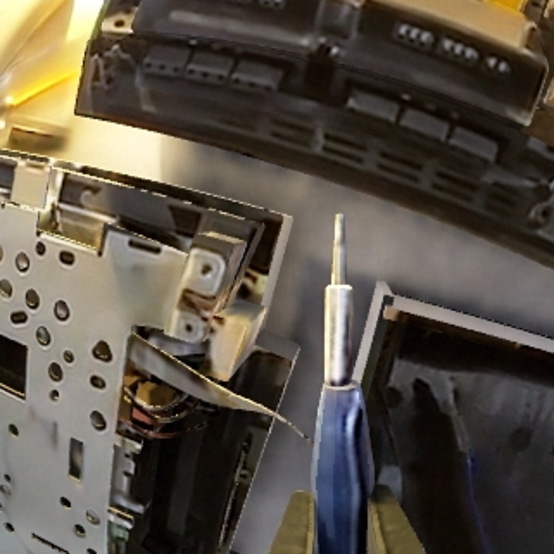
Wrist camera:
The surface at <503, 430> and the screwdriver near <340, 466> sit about 9.7 cm from each other.
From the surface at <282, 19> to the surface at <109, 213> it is 7.3 cm.
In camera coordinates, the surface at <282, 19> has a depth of 9.5 cm.
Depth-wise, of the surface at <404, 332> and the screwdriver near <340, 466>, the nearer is the screwdriver near <340, 466>.
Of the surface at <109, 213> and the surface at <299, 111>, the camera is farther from the surface at <109, 213>.
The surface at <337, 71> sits 9.8 cm from the camera.
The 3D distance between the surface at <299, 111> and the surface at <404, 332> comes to 8.2 cm.
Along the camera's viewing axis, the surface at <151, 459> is 13.8 cm out.
